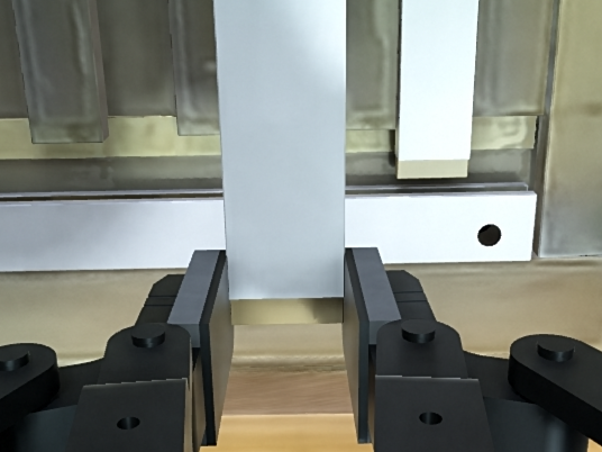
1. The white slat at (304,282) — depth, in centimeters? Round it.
15
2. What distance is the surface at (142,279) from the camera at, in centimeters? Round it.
26
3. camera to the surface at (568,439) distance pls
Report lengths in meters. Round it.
0.11
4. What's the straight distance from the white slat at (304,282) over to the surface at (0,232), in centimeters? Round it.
14
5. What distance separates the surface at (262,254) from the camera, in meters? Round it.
0.15
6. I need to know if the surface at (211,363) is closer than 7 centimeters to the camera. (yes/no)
No.
